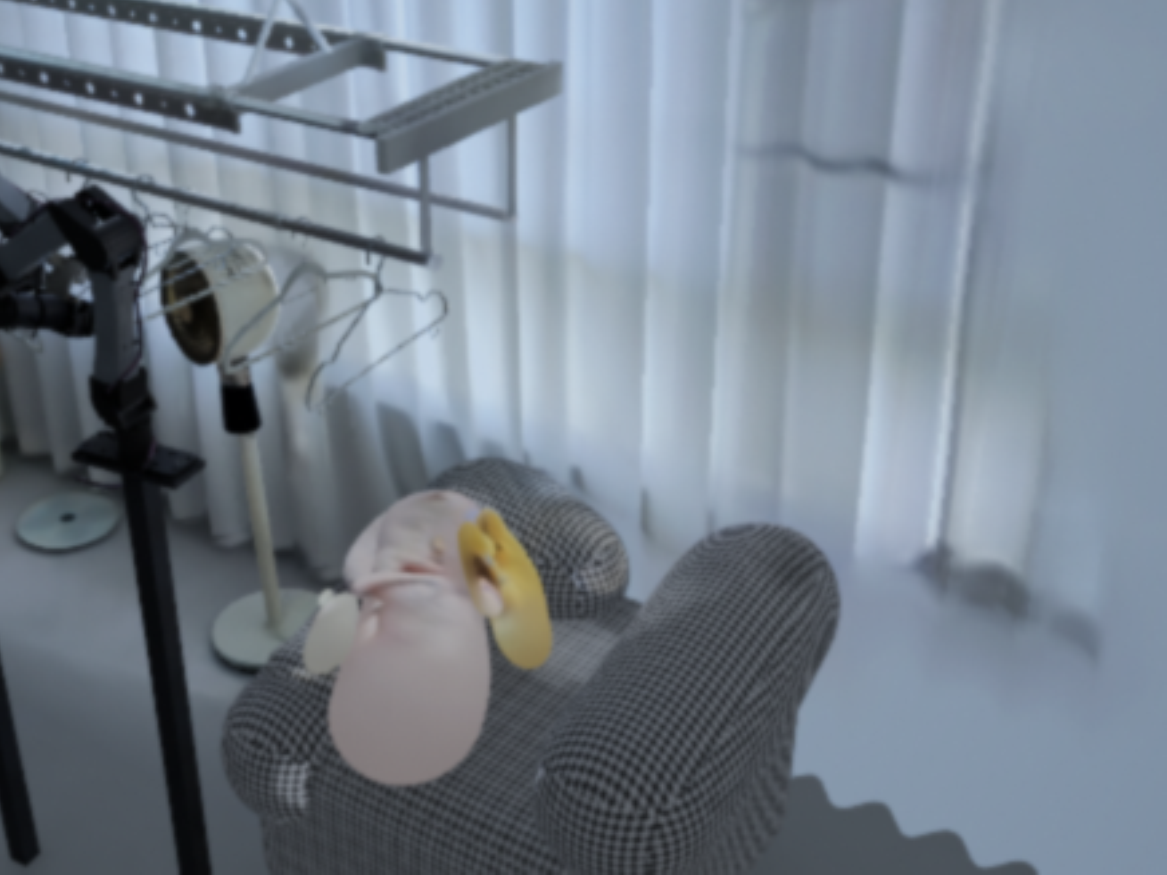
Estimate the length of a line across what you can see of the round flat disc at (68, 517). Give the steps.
Real size: about 28.6 cm
Opposite edges: (16, 528), (120, 507)
Size in the image = sqrt((120 - 16)^2 + (528 - 507)^2) = 106 px
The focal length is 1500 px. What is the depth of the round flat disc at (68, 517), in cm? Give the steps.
Depth = focal length * real size / size in the image = 1500 * 28.6 / 106 = 404.7 cm
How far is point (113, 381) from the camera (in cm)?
232.7
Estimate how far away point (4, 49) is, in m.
2.66
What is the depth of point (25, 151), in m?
2.87
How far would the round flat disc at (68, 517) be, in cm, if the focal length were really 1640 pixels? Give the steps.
Depth = focal length * real size / size in the image = 1640 * 28.6 / 106 = 442.5 cm
